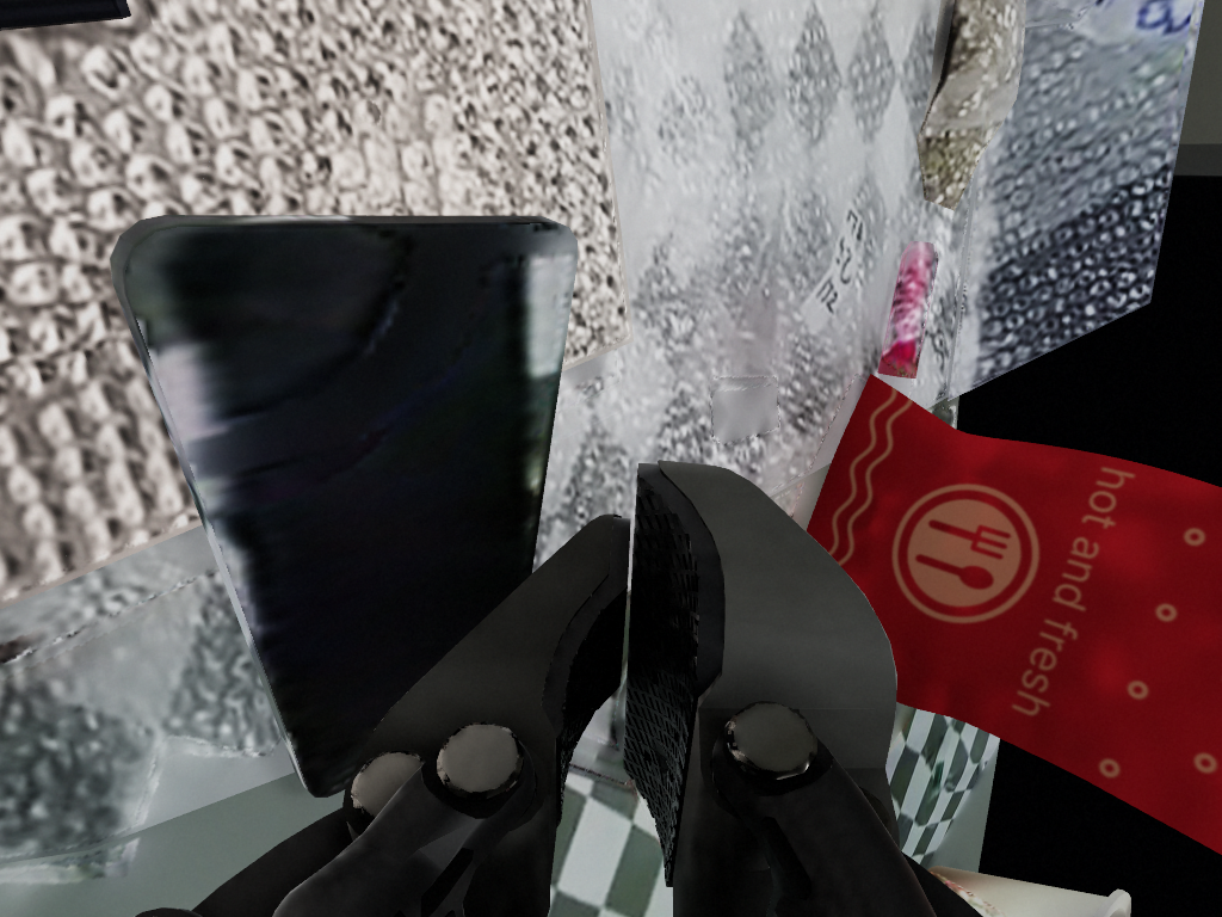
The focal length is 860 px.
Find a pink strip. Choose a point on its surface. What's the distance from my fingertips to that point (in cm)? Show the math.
Where the fingertips would meet: pixel (632, 524), depth ≈ 13.1 cm
Pink strip: pixel (911, 339), depth ≈ 35.0 cm
Forward = object depth - fingertip depth = 35.0 - 13.1 = 21.9 cm
Right of the fingertips ≈ 12.0 cm
Down from the fingertips ≈ -5.9 cm
Total distance = √(forward² + right² + down²) = √(21.9² + 12.0² + (-5.9)²) = 25.7 cm
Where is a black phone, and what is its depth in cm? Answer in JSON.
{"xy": [352, 370], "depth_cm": 15.7}
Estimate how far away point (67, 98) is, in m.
0.127
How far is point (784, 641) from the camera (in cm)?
8.3
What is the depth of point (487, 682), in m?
0.096
